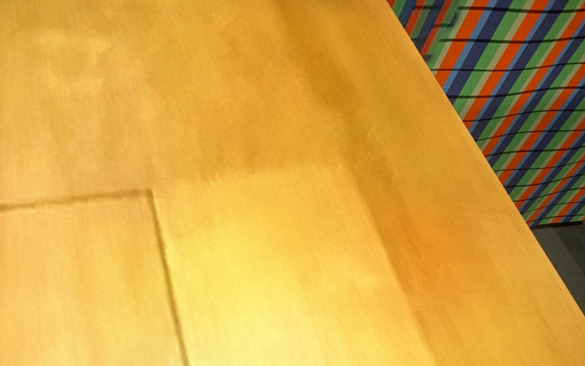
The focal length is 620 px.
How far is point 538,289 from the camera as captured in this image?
226 mm

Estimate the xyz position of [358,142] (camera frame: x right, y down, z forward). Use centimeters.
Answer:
(2.7, -1.6, 25.4)

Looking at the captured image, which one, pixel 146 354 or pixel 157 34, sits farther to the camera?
pixel 157 34

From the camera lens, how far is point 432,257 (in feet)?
0.736

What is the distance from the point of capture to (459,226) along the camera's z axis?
0.779 feet

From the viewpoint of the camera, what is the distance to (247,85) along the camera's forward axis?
0.261 metres

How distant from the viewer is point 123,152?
0.222m

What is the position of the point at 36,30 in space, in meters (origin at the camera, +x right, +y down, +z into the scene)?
(-0.104, -0.062, 0.253)

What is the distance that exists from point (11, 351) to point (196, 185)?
0.080 metres

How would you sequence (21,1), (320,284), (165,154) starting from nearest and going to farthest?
1. (320,284)
2. (165,154)
3. (21,1)

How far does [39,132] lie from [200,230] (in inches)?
2.69

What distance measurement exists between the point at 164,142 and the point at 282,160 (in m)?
0.045

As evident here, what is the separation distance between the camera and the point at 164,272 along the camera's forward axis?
19.5cm

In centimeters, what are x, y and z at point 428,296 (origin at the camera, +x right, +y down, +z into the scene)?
(4.7, 3.9, 21.3)

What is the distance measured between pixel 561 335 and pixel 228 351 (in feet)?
0.382

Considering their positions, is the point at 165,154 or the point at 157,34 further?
the point at 157,34

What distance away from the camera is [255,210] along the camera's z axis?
219mm

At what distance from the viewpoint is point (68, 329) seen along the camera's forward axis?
0.176 meters

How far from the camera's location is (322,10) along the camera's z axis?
312mm

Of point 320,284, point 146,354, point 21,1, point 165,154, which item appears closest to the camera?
point 146,354

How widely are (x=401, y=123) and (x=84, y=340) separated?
0.518 ft

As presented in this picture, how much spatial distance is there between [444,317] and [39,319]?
4.99 inches

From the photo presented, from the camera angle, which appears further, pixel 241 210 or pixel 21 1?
pixel 21 1
